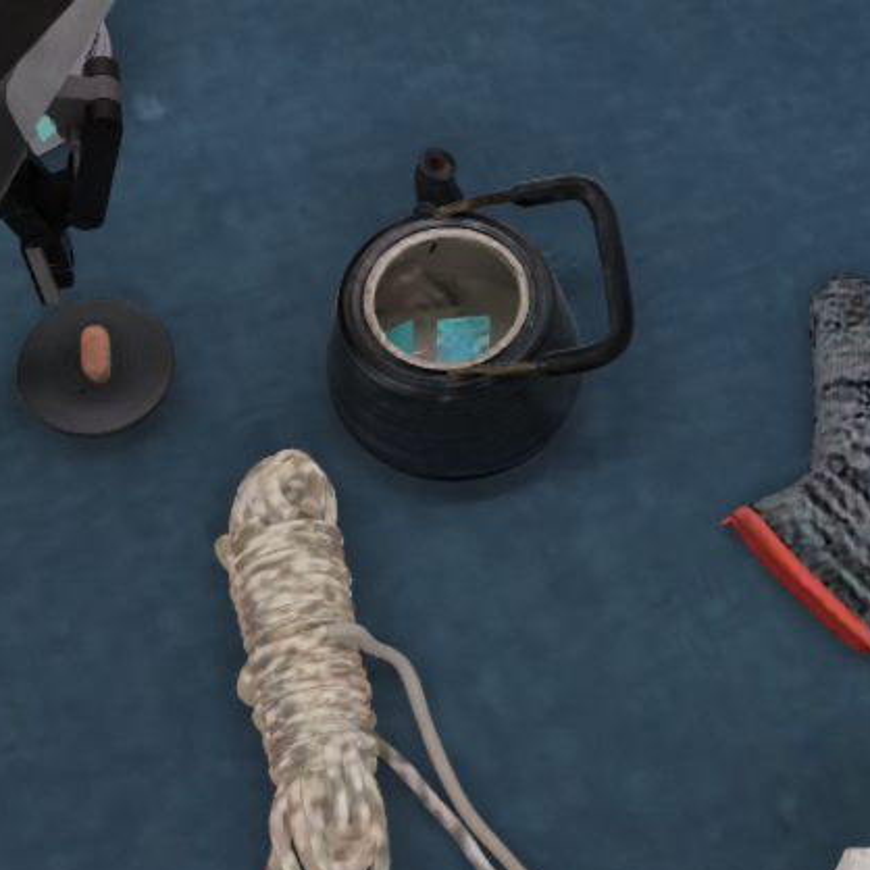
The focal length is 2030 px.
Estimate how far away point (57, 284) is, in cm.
72.3
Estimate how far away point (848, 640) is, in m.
0.72
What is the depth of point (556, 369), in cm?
71.0
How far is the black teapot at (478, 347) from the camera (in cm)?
74.1
